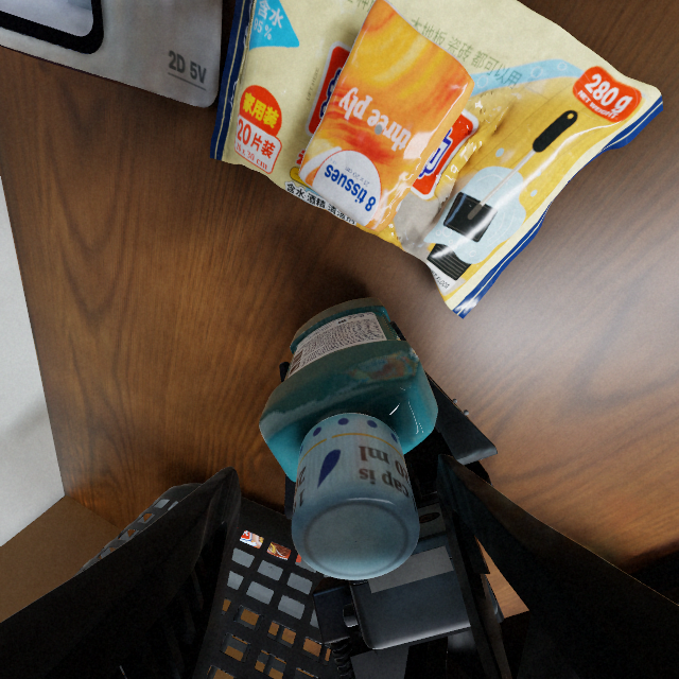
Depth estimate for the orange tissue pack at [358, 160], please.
142mm.
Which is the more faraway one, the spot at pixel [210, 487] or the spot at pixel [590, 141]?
The spot at pixel [590, 141].
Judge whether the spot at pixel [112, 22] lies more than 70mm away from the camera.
Yes.
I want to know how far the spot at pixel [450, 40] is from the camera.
142mm.
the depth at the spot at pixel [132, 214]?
272mm.
